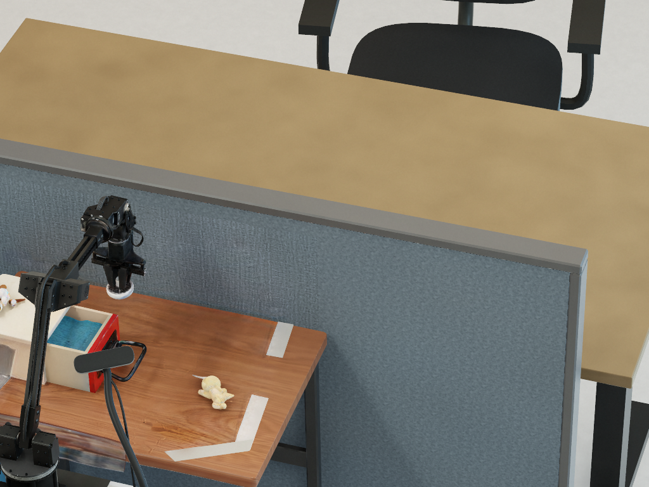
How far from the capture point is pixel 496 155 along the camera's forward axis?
512.1cm

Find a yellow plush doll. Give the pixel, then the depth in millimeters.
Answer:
[212, 383], 4462 millimeters

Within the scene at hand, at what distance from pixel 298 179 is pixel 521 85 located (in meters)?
0.855

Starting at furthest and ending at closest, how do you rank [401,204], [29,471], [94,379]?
[401,204] > [94,379] > [29,471]

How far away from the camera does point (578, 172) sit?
5.073 meters

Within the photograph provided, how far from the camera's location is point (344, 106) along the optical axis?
5.257m

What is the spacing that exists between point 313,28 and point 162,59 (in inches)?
14.16

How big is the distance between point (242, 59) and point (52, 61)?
1.304 feet

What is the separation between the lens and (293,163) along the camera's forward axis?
5.109 m

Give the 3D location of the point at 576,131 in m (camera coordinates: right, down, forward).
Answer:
(0.506, -0.225, 5.177)

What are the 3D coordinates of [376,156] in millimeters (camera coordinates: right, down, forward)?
(103, -172, 5123)

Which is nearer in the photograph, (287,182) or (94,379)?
(94,379)

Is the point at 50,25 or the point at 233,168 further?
the point at 50,25

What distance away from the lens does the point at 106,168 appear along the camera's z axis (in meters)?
4.561

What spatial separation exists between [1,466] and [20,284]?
29.7cm

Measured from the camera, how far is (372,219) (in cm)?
443.5

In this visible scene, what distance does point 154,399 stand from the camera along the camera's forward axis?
447.3 cm

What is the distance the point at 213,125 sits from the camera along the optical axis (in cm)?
521.5
